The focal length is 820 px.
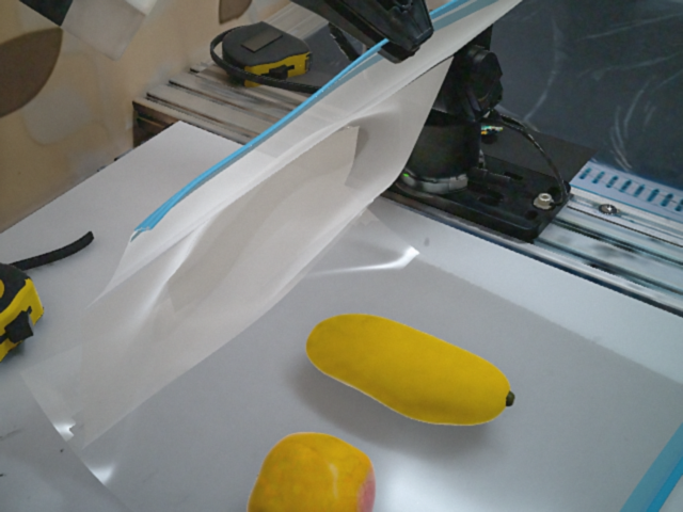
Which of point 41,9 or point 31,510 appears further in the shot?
point 31,510

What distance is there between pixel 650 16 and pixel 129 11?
0.764 m

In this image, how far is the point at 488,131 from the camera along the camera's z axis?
69.1cm

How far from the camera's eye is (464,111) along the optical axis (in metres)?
0.580

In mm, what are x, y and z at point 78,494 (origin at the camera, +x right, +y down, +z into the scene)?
(-145, 132, 450)

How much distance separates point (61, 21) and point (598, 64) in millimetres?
648

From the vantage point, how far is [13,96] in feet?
2.233

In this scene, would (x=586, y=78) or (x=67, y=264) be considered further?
(x=586, y=78)

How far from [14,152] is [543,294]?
457 millimetres

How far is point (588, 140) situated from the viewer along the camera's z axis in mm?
690

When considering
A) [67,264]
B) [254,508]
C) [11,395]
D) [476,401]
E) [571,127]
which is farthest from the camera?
[571,127]

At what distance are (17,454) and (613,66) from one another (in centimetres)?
62.3

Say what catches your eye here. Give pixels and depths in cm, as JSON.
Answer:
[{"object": "yellow elongated produce", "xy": [355, 348], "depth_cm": 47.0}]

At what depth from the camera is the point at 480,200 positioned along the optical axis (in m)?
0.621

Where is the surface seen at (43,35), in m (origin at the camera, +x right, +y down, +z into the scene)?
(-0.250, -0.184, 0.683)

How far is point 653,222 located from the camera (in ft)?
1.979

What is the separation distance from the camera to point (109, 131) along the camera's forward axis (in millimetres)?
775

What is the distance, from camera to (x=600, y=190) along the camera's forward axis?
636mm
